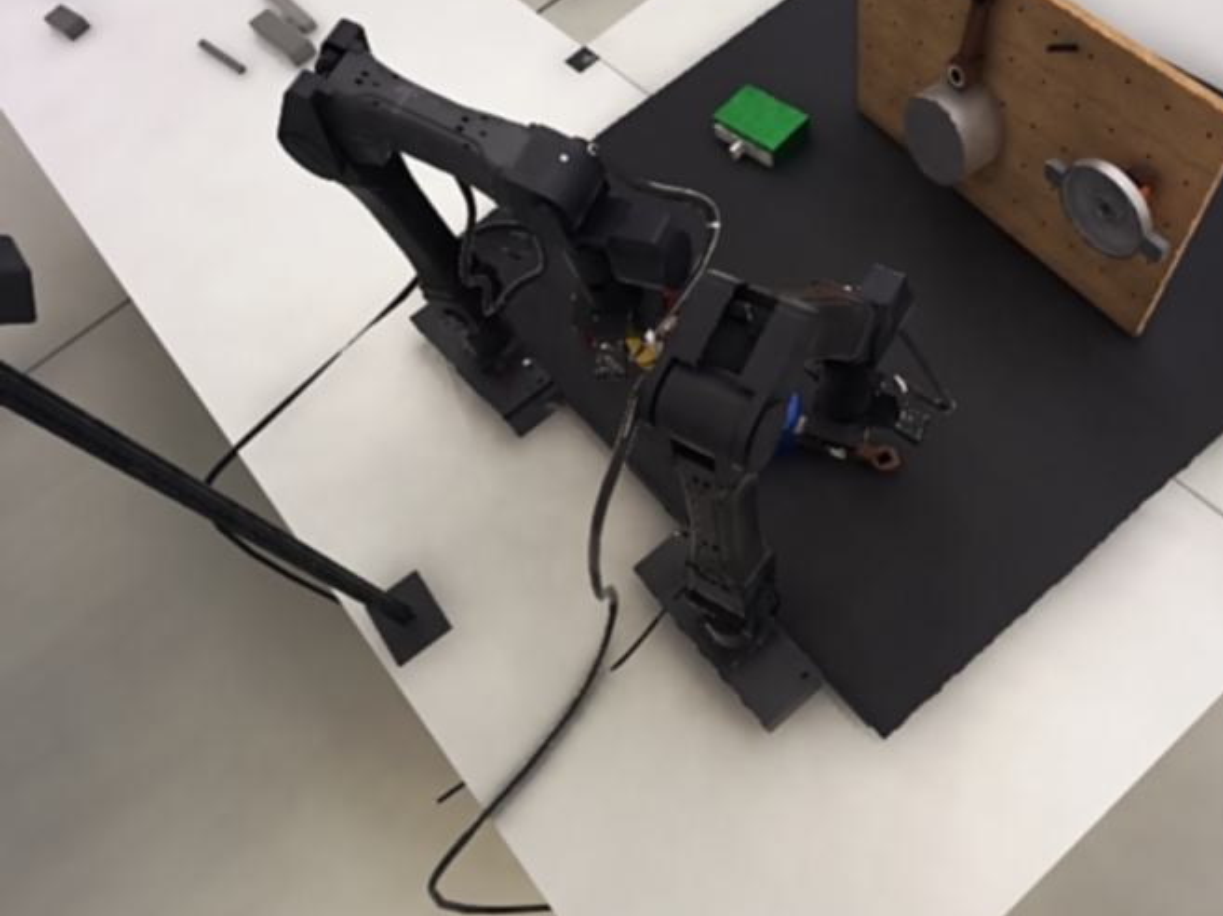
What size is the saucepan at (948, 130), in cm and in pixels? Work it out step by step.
True size ≈ 12.6 cm
Edge pixels: (912, 155), (994, 100)
Size in pixels = √((994 − 912)² + (155 − 100)²) = 99 px
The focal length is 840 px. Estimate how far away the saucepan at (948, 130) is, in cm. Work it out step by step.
Distance from the camera = focal length × true size ÷ size in pixels = 840 × 12.6 ÷ 99 = 106.9 cm
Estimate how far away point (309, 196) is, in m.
1.417
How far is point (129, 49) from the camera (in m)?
1.667
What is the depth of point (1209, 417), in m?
0.996
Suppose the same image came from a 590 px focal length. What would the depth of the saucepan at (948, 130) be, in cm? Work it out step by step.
Distance from the camera = focal length × true size ÷ size in pixels = 590 × 12.6 ÷ 99 = 75.1 cm
